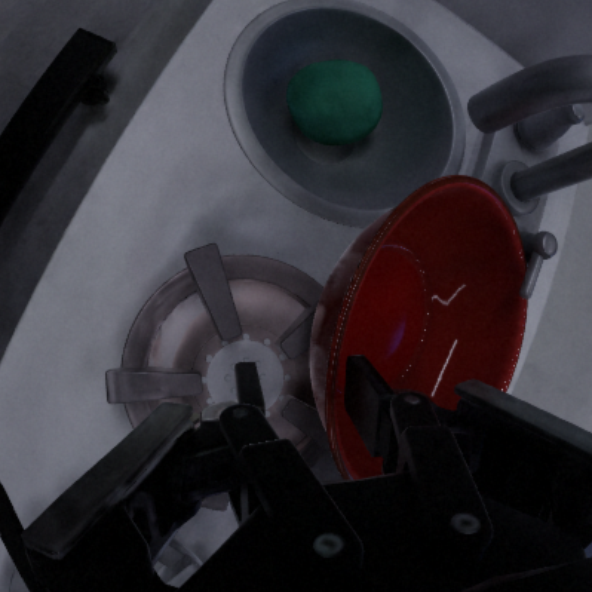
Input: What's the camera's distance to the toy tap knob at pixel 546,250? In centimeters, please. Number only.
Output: 23.0
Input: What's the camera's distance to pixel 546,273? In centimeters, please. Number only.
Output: 31.1
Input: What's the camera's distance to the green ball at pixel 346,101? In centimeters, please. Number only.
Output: 27.9
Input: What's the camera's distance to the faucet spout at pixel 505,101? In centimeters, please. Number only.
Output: 17.0
